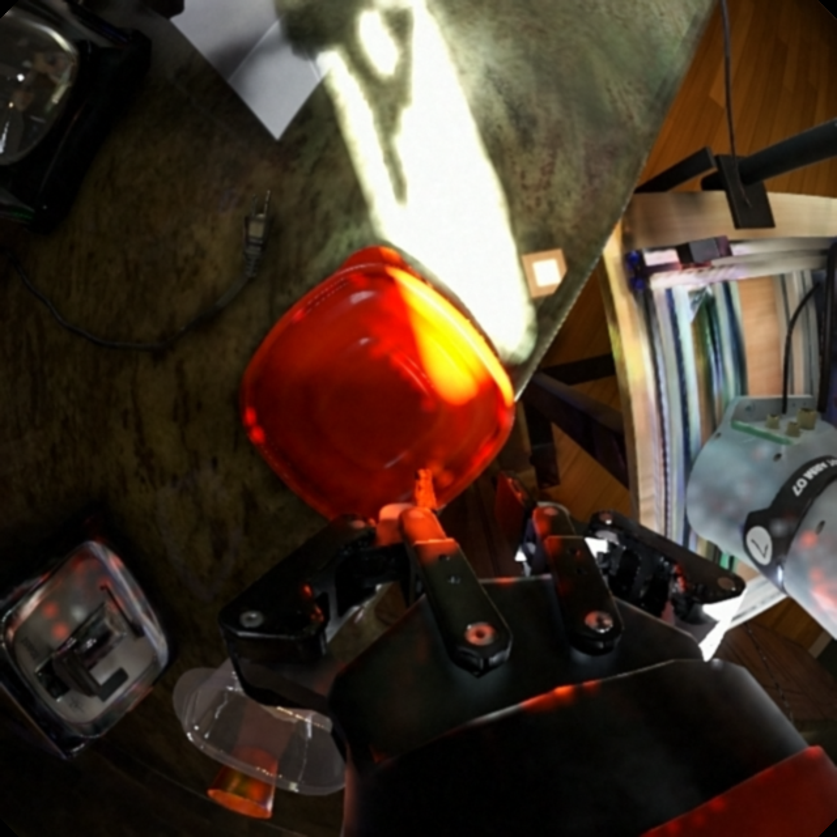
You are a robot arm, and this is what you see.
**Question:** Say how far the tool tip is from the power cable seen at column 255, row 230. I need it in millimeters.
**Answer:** 192 millimeters, roughly.

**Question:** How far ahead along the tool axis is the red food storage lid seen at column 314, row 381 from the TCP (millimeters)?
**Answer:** The red food storage lid seen at column 314, row 381: 89 millimeters.

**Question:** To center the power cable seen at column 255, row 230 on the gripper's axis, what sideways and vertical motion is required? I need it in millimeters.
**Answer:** Aligning the claw with the power cable seen at column 255, row 230 in gripper coordinates takes 113 millimeters left and 130 millimeters up.

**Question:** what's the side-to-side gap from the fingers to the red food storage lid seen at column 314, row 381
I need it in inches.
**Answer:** From here, 3.1 inches left.

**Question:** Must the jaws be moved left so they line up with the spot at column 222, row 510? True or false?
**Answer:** true

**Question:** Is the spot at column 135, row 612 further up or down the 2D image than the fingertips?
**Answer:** The spot at column 135, row 612 is further down in the 2D image.

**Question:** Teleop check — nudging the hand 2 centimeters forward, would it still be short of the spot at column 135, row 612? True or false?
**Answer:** true

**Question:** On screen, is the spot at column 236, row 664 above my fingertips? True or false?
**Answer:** False.

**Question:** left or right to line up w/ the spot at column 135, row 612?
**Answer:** Should be left.

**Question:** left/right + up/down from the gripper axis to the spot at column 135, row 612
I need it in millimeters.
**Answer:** The in-plane displacement from the gripper axis to the spot at column 135, row 612 amounts to 255 millimeters left and 148 millimeters down.

